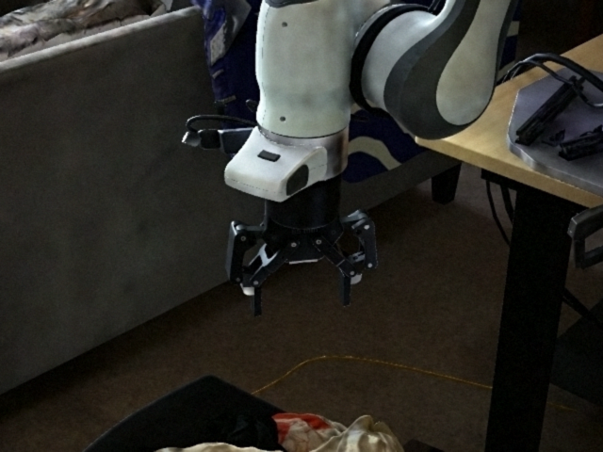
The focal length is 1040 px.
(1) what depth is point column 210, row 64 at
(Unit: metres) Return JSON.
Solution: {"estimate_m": 1.80}
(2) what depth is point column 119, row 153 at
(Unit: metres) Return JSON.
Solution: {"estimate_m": 1.80}
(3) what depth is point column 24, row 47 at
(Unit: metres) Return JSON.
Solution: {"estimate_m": 1.64}
